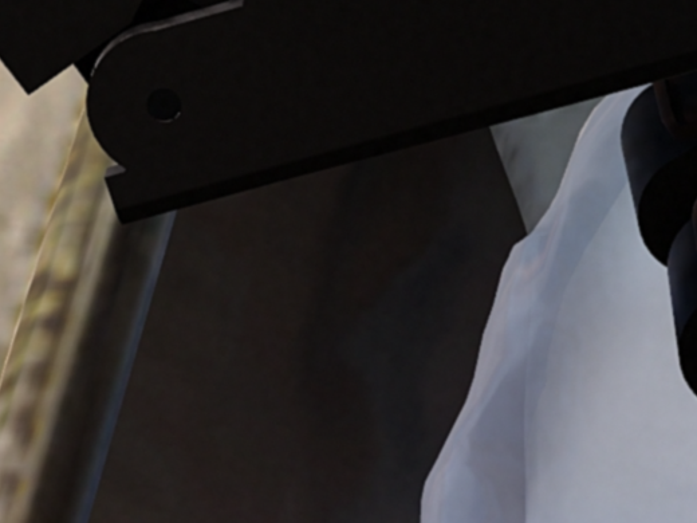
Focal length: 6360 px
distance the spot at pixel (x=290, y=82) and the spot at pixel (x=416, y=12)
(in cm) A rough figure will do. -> 1 cm
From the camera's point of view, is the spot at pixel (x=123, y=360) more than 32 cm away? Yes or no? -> yes
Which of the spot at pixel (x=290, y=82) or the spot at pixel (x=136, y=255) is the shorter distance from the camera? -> the spot at pixel (x=290, y=82)
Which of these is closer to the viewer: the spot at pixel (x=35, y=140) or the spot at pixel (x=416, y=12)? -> the spot at pixel (x=416, y=12)
